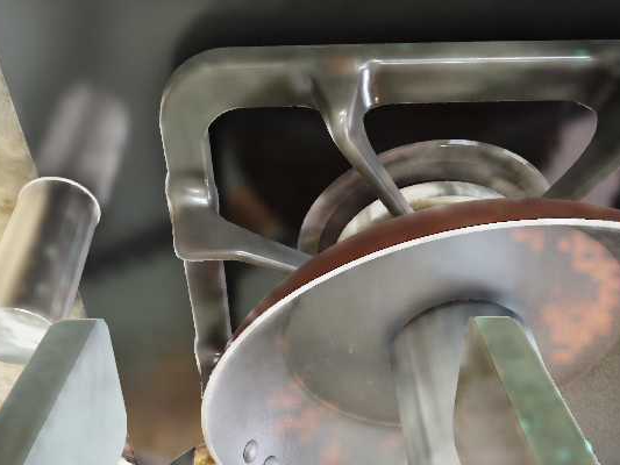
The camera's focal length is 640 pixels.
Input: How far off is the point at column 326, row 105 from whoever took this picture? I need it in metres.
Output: 0.200
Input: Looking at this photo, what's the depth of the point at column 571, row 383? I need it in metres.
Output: 0.294
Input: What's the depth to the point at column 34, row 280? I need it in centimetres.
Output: 23.0
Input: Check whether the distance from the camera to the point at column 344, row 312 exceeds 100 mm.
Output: Yes
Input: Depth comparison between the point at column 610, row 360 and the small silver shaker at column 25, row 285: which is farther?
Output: point at column 610, row 360
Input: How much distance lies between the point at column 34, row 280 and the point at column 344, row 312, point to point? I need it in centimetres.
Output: 11.6
